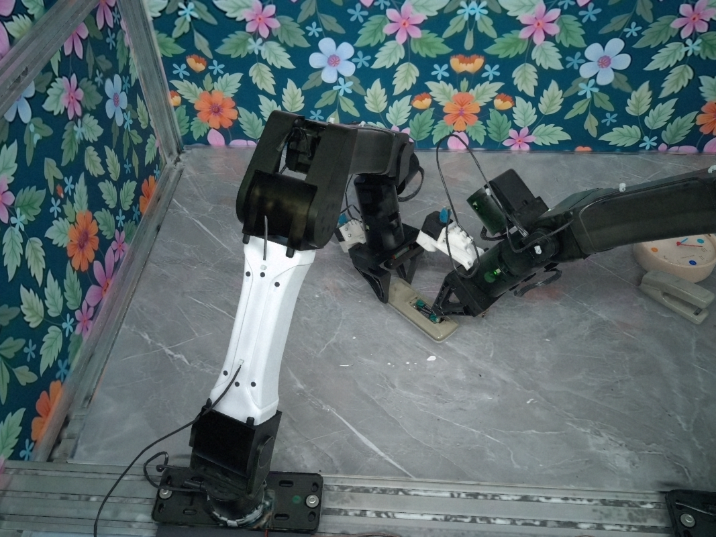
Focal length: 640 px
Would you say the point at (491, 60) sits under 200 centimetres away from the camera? yep
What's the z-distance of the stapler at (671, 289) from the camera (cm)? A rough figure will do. 98 centimetres
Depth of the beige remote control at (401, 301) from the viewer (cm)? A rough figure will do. 99 centimetres
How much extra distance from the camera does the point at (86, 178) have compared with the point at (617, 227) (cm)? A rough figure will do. 37 centimetres
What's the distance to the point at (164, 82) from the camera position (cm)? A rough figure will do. 125 centimetres
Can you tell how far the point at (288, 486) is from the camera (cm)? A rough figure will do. 77 centimetres
